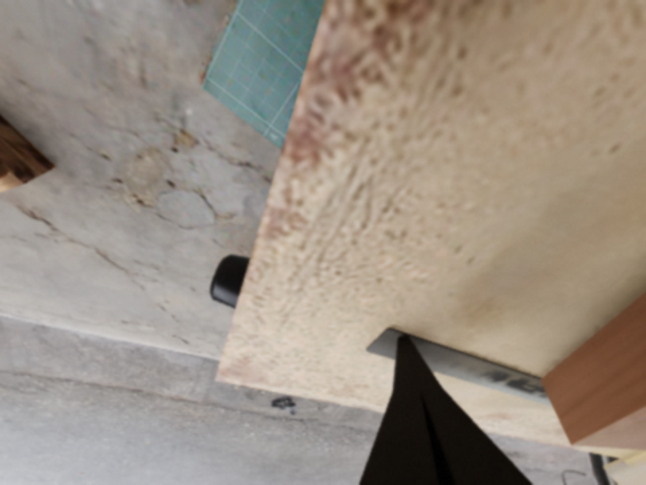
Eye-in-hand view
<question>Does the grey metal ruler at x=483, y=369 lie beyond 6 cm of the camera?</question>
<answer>yes</answer>
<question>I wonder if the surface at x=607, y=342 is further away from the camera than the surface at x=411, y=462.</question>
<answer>yes</answer>
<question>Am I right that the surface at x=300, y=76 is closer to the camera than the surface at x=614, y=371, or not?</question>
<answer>no</answer>
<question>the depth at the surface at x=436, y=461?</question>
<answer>7.1 cm</answer>
